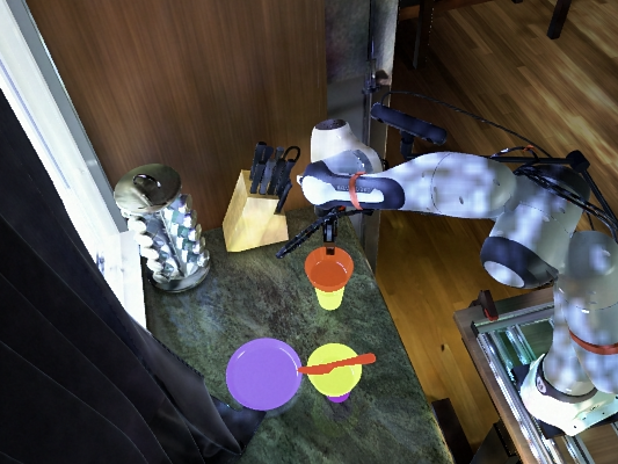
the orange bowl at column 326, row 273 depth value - 142 cm
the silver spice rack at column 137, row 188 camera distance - 133 cm
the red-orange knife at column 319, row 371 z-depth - 124 cm
